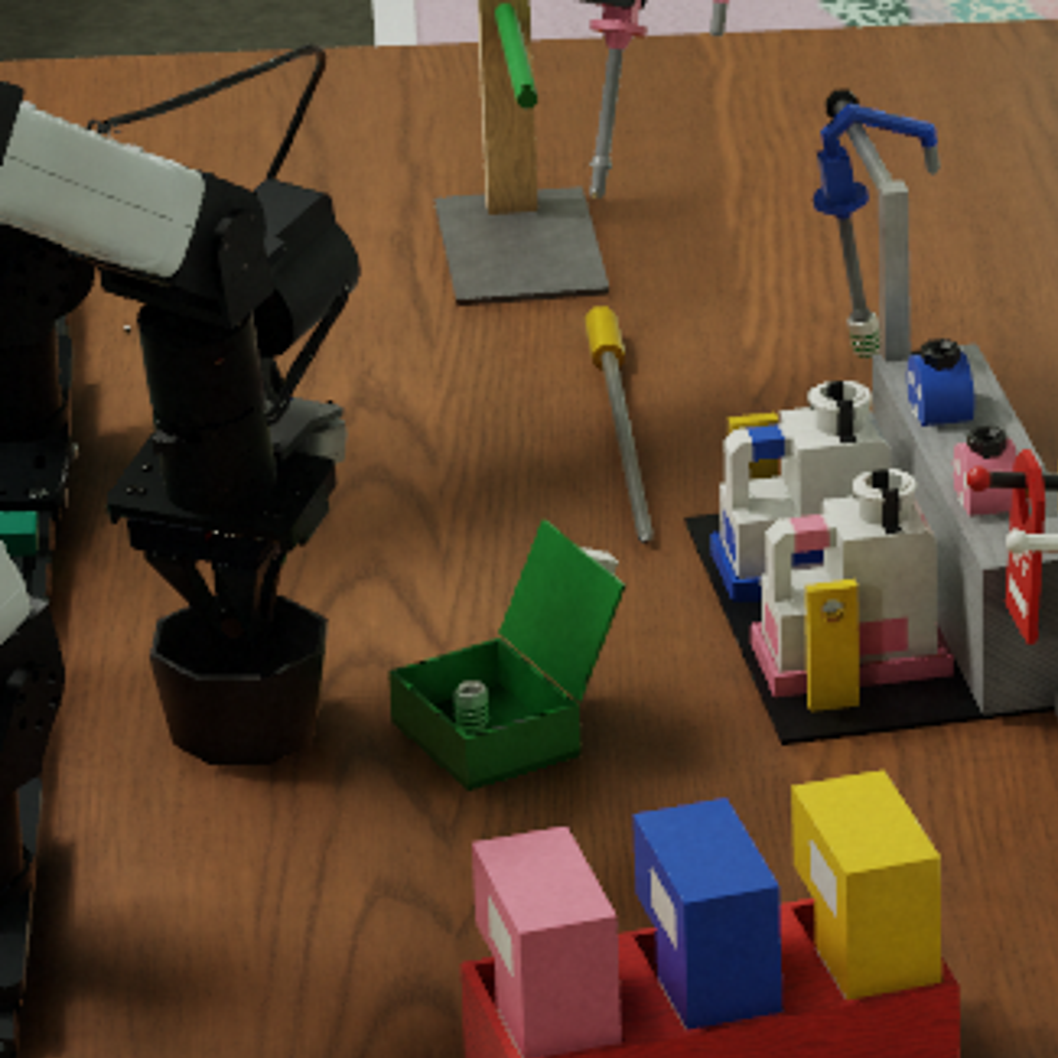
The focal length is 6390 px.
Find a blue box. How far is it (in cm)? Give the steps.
Pixel: (701, 948)
Edge pixels: (692, 804), (731, 1021)
Apparent size = √((731 - 692)² + (1021 - 804)²) = 220 px
Actual size ≈ 10.7 cm
Depth = focal length × actual size / apparent size = 6390 × 10.7 / 220 = 310.8 cm
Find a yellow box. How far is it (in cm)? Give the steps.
Pixel: (854, 838)
Edge pixels: (852, 774), (890, 992)
Apparent size = √((890 - 852)² + (992 - 774)²) = 221 px
Actual size ≈ 10.8 cm
Depth = focal length × actual size / apparent size = 6390 × 10.8 / 221 = 312.3 cm
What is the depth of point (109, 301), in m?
3.752
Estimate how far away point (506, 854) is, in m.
2.964
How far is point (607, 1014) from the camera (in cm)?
294.1
